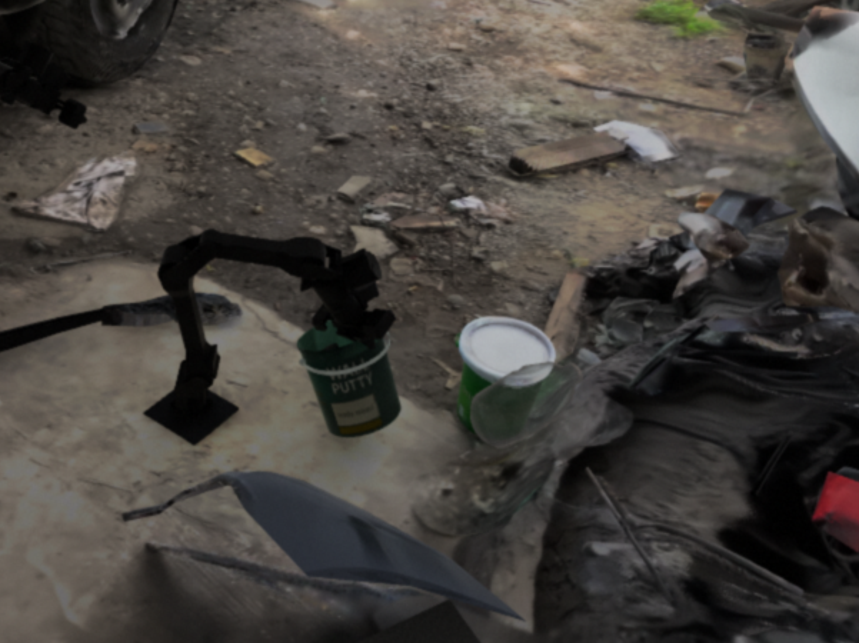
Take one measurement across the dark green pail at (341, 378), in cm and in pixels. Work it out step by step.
Real size ≈ 16.6 cm
Edge pixels: (311, 383), (391, 370)
Size in pixels = √((391 − 311)² + (383 − 370)²) = 81 px
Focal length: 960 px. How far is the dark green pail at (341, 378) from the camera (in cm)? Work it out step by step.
Distance from the camera = focal length × real size ÷ size in pixels = 960 × 16.6 ÷ 81 = 196.7 cm
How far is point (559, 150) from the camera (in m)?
3.307
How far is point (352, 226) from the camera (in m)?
2.791
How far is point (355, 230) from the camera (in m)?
2.775
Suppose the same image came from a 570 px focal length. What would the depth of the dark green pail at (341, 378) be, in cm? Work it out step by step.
Distance from the camera = focal length × real size ÷ size in pixels = 570 × 16.6 ÷ 81 = 116.8 cm
